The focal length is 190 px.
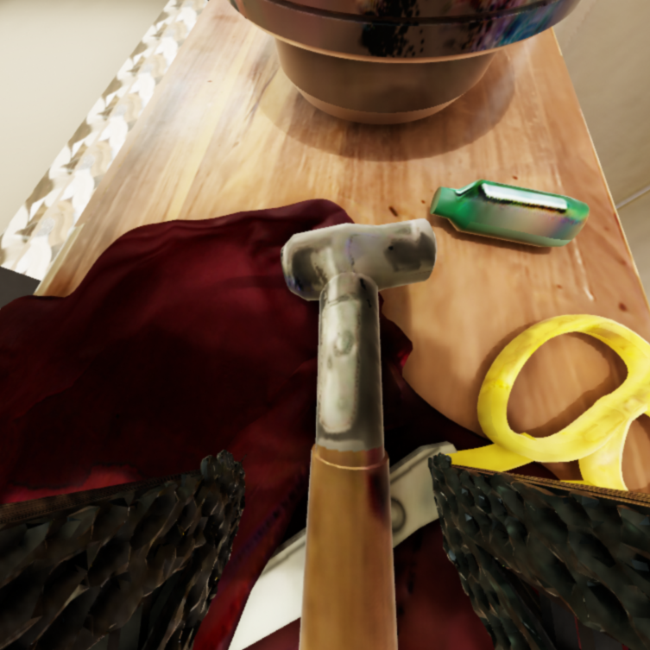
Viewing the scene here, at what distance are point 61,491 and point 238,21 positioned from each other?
1.262 feet

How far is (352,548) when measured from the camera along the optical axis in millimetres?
49

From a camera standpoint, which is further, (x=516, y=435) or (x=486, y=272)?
(x=486, y=272)

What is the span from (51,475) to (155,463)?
1.47 inches

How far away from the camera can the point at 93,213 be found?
0.126m

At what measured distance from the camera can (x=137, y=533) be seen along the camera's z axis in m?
0.025

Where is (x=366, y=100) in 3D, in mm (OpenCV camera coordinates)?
(26, -140, 122)

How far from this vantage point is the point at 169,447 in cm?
7.6

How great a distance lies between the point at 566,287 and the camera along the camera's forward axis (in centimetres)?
10.7

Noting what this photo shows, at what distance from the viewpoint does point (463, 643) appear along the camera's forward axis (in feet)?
0.205

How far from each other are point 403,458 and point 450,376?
0.044 m

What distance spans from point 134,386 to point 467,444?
0.142 metres

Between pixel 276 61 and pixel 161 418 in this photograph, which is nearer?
pixel 161 418

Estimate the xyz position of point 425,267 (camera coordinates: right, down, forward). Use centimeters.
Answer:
(3.6, -2.1, 7.0)

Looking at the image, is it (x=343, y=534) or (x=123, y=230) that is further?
(x=123, y=230)

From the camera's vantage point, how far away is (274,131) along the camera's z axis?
146 millimetres

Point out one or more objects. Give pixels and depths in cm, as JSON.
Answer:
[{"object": "hammer", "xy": [359, 552], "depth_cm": 4.9}, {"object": "small green cylinder", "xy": [495, 211], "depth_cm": 9.9}]

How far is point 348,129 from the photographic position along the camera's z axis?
0.480 ft
